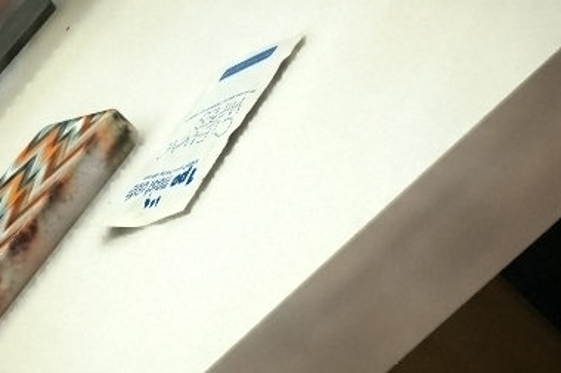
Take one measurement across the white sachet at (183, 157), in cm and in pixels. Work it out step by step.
True size ≈ 8.1 cm
Opposite edges: (127, 226), (283, 38)
Size in the image = √((283 - 127)² + (226 - 38)²) = 244 px
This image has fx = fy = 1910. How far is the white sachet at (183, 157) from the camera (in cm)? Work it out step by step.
Distance = focal length × true size / size in the image = 1910 × 8.1 / 244 = 63.4 cm
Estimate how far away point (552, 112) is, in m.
0.47
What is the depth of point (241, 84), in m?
0.62
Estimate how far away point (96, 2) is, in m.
0.93
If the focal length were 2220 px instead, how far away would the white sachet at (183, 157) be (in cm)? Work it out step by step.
Distance = focal length × true size / size in the image = 2220 × 8.1 / 244 = 73.7 cm
